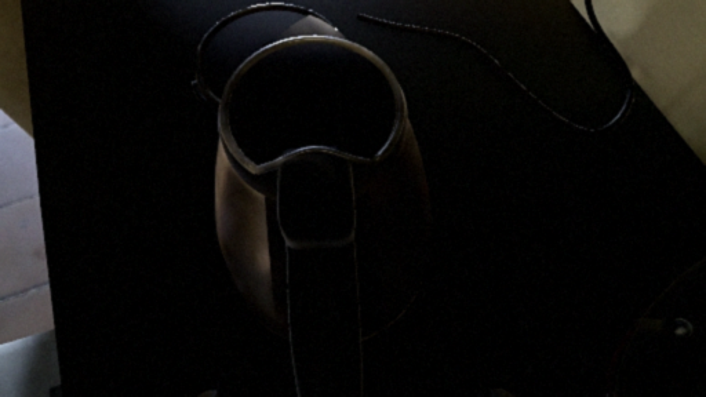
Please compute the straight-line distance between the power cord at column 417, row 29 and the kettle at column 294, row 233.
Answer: 0.38 meters
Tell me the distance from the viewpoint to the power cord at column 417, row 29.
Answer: 0.49 meters
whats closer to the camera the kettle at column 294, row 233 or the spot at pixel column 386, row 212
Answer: the kettle at column 294, row 233
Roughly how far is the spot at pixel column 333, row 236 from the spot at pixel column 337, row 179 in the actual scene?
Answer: 0.02 meters
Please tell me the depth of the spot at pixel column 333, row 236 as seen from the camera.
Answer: 0.18 meters
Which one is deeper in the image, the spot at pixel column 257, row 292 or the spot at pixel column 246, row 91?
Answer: the spot at pixel column 257, row 292
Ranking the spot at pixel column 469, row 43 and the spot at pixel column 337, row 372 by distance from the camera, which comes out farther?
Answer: the spot at pixel column 469, row 43
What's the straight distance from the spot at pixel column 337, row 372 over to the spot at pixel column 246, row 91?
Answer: 0.13 meters
